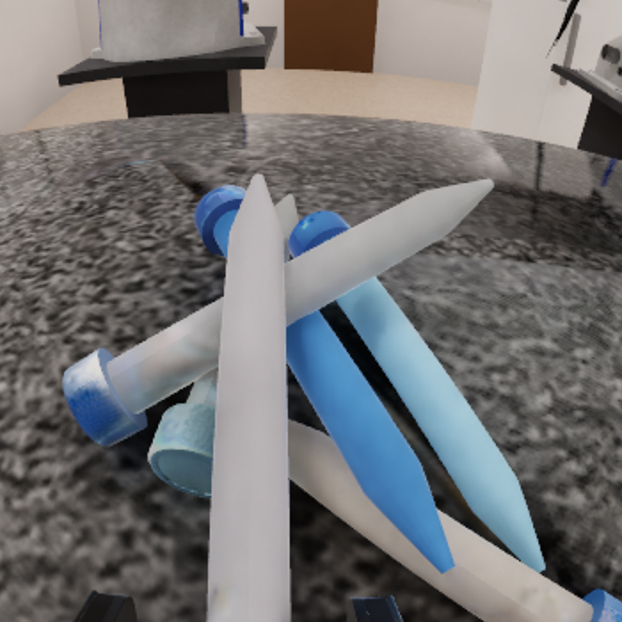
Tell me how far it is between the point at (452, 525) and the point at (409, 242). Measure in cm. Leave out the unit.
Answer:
6.6
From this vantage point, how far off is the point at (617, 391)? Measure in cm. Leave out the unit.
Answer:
12.4
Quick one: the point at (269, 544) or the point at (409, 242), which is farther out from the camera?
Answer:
point at (409, 242)
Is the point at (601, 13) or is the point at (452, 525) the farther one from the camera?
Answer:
point at (601, 13)
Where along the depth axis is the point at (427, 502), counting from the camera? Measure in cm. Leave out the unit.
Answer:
7.9
